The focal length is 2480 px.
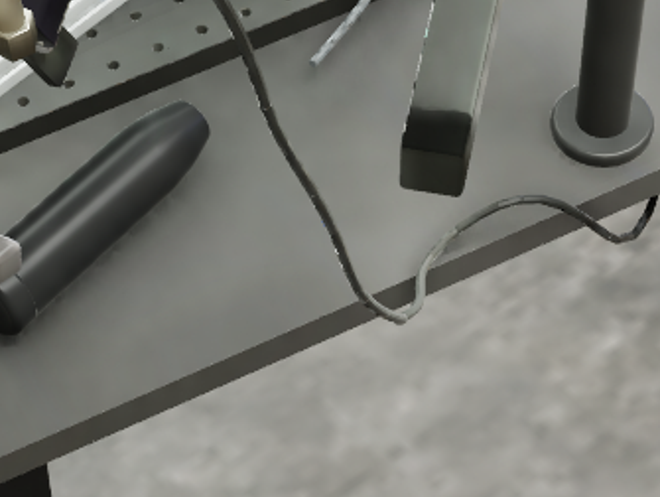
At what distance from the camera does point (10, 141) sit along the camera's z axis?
4.062 ft

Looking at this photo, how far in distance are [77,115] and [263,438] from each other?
0.956 metres

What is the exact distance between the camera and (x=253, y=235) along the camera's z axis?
3.971 feet

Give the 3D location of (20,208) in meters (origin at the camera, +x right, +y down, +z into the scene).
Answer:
(-0.153, -0.020, 1.220)

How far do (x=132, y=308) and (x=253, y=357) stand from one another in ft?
0.205

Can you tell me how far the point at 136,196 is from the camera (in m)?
1.186

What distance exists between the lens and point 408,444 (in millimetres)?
2174

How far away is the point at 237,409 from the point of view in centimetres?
219.5

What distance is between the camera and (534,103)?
1265mm

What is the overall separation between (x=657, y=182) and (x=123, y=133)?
268 millimetres

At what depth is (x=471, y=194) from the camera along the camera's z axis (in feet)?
4.028

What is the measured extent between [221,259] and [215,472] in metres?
0.970

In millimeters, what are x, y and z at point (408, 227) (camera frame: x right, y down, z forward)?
(38, -10, 1214)

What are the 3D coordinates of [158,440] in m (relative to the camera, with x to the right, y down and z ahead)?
(-0.151, 0.169, 2.171)

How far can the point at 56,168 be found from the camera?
48.65 inches

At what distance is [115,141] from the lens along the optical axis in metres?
1.199
